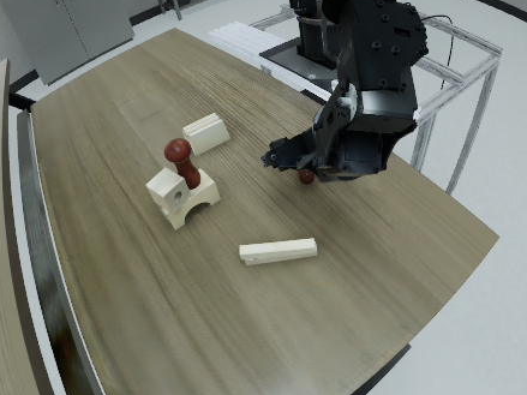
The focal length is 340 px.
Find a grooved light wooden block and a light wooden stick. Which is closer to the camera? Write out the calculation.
Grooved light wooden block: at (199, 137), depth ≈ 41.6 cm
Light wooden stick: at (253, 253), depth ≈ 30.7 cm
Compare the depths: 30.7 < 41.6
Answer: light wooden stick
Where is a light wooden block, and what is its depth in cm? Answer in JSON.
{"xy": [204, 190], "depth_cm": 35.6}
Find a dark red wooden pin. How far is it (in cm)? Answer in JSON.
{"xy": [178, 149], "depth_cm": 31.5}
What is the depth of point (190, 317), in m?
0.30
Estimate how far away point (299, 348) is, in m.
0.26
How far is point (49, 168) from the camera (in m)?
0.49
